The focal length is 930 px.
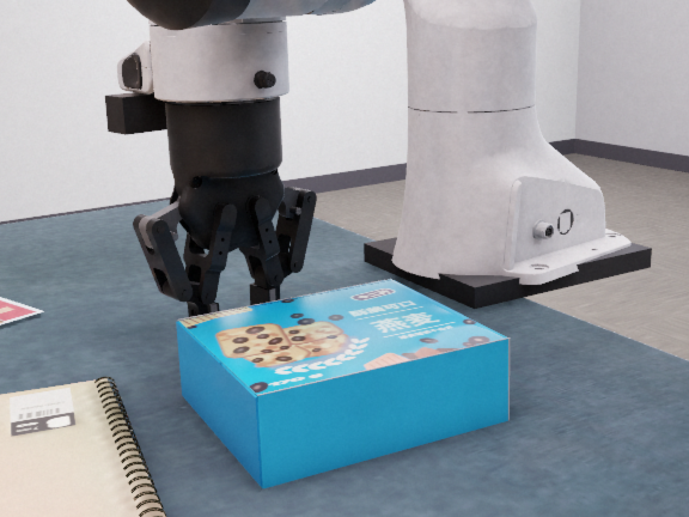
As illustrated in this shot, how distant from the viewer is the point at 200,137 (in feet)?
1.916

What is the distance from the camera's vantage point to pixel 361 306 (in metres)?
0.611

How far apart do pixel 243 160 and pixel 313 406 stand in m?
0.174

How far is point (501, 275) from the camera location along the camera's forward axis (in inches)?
30.87

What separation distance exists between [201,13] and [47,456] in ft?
0.846

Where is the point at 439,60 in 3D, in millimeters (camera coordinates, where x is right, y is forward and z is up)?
(78, 764, 162)

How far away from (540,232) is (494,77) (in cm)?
13.8

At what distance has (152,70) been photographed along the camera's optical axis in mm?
598

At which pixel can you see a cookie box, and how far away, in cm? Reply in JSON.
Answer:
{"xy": [264, 375], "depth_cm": 50.6}

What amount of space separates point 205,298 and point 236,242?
0.142 feet

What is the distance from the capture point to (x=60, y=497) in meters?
0.478

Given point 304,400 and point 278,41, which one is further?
point 278,41

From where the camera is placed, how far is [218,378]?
533 millimetres

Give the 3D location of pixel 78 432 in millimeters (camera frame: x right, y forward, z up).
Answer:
(-157, 548, -102)

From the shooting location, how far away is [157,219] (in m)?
0.586

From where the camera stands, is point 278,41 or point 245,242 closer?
point 278,41

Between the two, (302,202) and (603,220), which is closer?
(302,202)

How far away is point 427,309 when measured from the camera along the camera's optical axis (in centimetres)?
60.3
